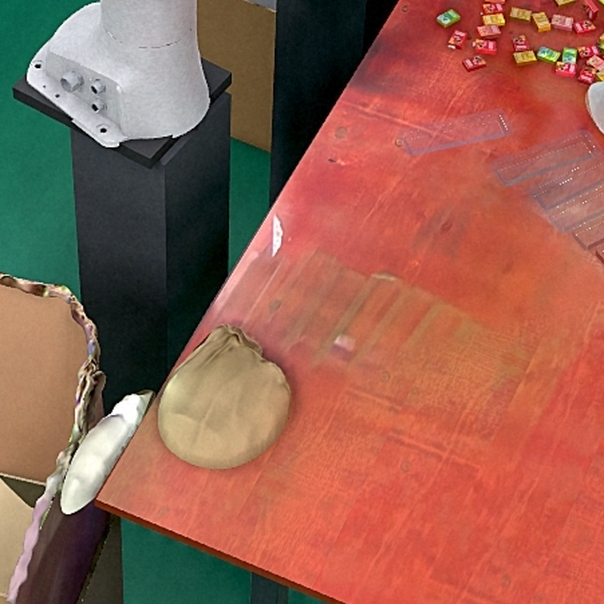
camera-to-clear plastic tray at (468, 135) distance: 9 ft
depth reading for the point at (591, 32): 9 ft
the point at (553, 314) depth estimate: 8 ft
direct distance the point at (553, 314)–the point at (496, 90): 1 ft
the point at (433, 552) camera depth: 8 ft
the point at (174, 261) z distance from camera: 9 ft
